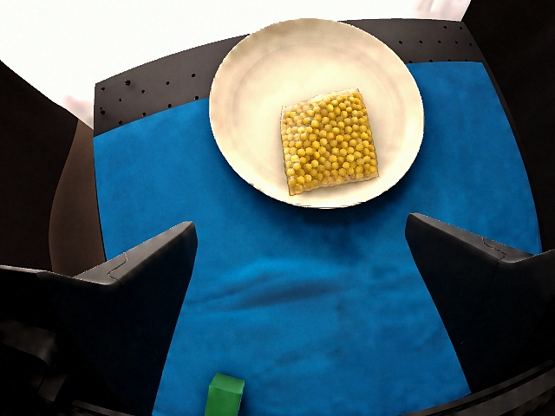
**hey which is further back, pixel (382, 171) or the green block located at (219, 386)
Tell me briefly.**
Pixel (382, 171) is the farther one.

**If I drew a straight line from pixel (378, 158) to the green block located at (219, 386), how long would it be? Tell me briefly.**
Close to 24.9 cm.

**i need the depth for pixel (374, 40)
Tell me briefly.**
Somewhere near 24.6 cm.

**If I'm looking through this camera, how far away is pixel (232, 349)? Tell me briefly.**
Pixel (232, 349) sits about 23.6 cm away.

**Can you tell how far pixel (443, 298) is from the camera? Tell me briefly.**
Roughly 8.2 cm from the viewpoint.

